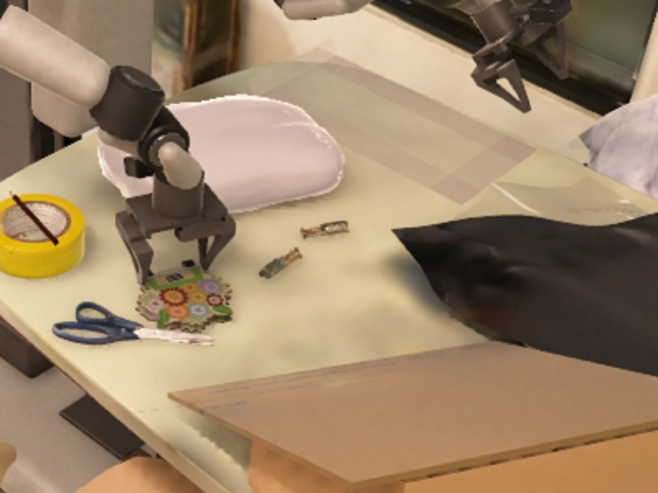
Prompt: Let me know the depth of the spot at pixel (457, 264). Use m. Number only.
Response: 1.48

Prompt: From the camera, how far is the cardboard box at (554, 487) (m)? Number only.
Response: 1.03

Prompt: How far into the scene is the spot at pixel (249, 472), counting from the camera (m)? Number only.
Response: 1.22

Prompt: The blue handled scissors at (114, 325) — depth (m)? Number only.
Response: 1.39

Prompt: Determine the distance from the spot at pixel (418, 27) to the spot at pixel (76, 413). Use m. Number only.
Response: 1.19

